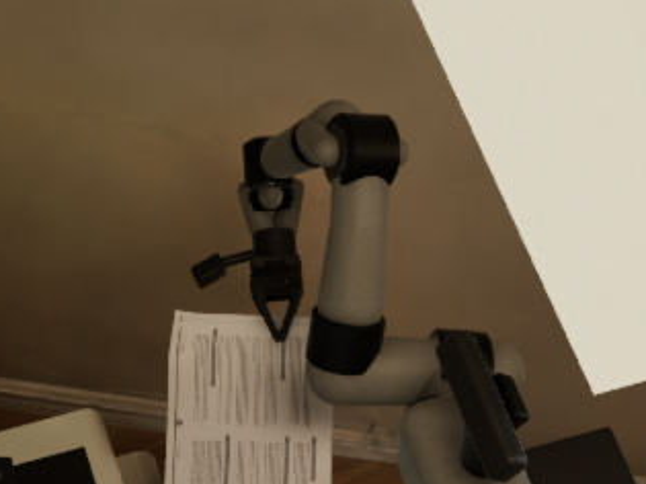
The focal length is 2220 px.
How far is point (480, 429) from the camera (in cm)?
238.0
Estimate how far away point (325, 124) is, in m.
2.604
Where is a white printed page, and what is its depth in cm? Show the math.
Location: (247, 402)
Edges: (166, 435), (329, 440)
Span in pixels = sqrt((329 - 166)^2 + (440 - 435)^2) = 163 px
True span: about 20.9 cm
Distance = focal length * true span / span in pixels = 2220 * 20.9 / 163 = 284.7 cm
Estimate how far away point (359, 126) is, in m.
2.533
